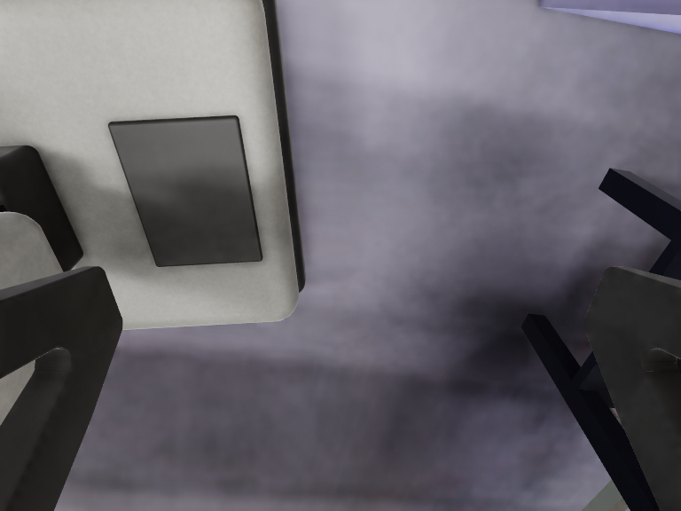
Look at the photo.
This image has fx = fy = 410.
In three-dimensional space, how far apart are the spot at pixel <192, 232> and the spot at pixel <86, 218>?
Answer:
13.7 cm
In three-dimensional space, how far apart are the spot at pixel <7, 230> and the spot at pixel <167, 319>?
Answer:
35.6 cm
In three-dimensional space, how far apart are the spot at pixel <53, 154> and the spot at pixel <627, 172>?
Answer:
87.6 cm
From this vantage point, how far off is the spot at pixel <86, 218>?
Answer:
53.2 cm
